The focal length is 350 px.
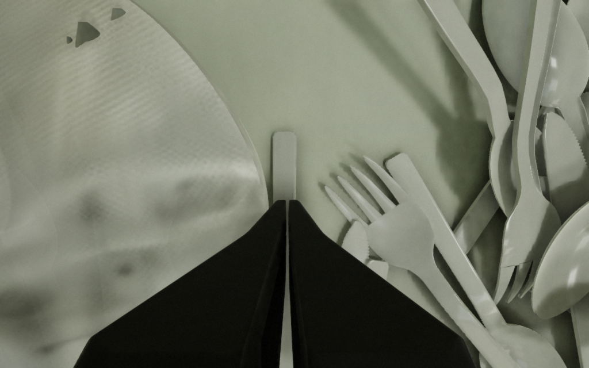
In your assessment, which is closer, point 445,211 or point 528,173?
point 528,173

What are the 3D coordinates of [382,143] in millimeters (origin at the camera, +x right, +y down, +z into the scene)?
(36, -17, 142)

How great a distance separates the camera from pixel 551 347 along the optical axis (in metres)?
0.142

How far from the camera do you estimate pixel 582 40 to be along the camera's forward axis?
0.403 ft

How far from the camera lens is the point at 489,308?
139 millimetres

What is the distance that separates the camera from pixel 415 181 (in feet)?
0.454

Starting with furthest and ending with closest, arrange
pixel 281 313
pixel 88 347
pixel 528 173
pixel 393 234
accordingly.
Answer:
pixel 393 234, pixel 528 173, pixel 281 313, pixel 88 347

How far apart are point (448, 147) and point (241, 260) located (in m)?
0.111

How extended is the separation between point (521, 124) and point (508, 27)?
3.6 cm

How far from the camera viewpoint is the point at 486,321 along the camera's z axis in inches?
5.57

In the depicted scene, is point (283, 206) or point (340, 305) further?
point (283, 206)

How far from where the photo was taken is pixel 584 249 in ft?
0.429

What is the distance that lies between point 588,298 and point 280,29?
160mm

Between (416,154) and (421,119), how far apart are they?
0.55 inches

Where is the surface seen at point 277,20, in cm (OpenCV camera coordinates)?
(-0.7, -6.4, 13.5)

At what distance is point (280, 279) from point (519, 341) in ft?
0.390

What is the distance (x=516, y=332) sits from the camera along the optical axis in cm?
14.5

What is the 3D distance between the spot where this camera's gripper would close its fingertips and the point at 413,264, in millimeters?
60

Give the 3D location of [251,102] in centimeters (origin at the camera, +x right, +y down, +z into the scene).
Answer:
(-1.7, -3.3, 13.9)

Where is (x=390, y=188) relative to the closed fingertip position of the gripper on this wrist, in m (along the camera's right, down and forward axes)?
(0.040, -0.009, 0.022)

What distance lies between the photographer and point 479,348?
0.139 m

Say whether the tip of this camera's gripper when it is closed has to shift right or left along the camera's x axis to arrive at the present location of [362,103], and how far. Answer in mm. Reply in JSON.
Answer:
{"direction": "right", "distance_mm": 29}

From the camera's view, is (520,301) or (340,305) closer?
(340,305)

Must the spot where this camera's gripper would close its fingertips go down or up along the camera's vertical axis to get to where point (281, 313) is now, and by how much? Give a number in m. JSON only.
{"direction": "down", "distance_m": 0.025}

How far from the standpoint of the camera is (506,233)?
12.4 cm

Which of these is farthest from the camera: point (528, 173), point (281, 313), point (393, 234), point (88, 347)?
point (393, 234)

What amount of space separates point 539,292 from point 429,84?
0.089m
